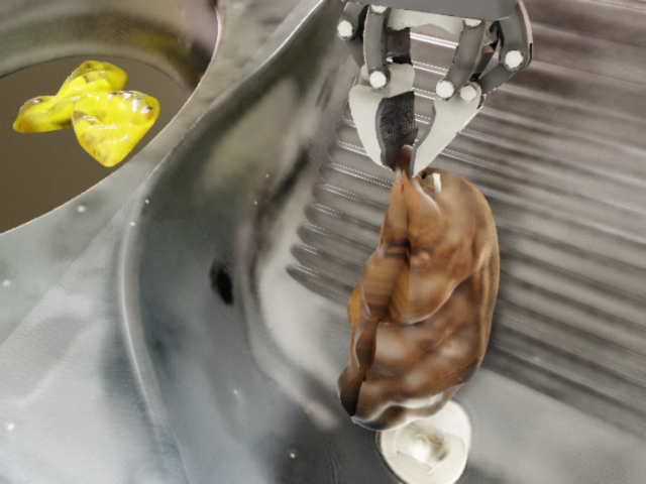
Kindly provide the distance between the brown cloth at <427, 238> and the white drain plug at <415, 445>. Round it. 17 cm or so.
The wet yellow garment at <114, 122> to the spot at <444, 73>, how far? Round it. I get 36 cm.
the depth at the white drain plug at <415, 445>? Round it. Roughly 39 cm from the viewpoint.
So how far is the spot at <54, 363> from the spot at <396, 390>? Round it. Just about 20 cm.
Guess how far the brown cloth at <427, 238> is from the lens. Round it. The camera is 31 cm from the brown cloth at <427, 238>.
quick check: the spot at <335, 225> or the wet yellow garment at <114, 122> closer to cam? The nearer one is the spot at <335, 225>.
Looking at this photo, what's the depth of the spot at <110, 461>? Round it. 28 cm.
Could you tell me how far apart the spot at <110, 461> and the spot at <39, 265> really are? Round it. Roughly 14 cm in a straight line.
